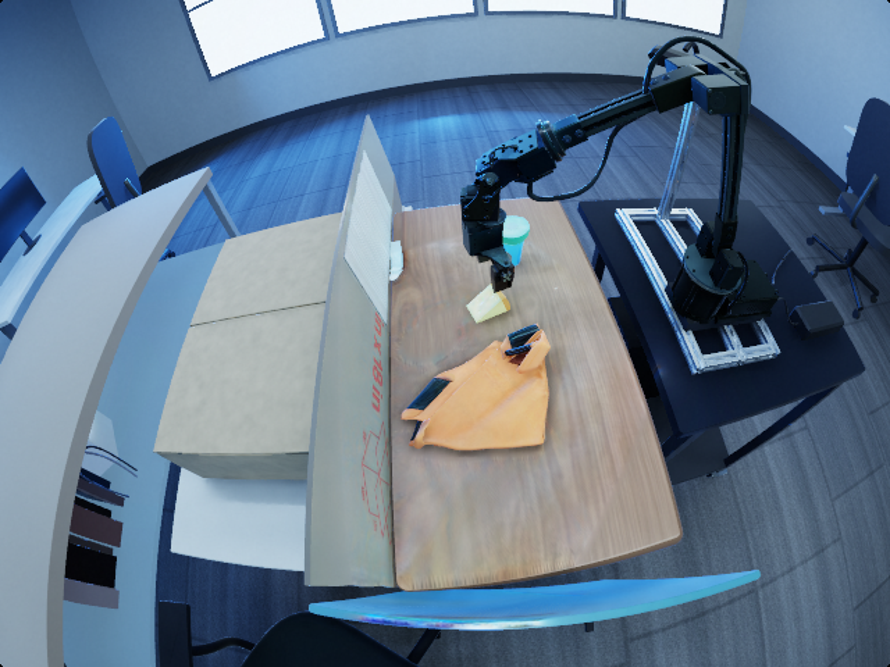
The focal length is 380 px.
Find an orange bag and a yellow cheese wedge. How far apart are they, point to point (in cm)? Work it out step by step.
Orange bag: at (505, 405), depth ≈ 46.6 cm
Yellow cheese wedge: at (481, 305), depth ≈ 56.6 cm
Offset across the image ≈ 13.3 cm
Depth offset = 56.6 - 46.6 = 10.0 cm
Distance = √(offset across the image² + depth offset²) = √(13.3² + 10.0²) = 16.6 cm
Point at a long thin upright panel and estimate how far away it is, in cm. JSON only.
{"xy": [348, 435], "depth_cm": 37.2}
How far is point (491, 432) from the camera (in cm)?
45.0
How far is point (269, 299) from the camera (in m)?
0.62
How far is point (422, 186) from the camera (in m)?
2.17
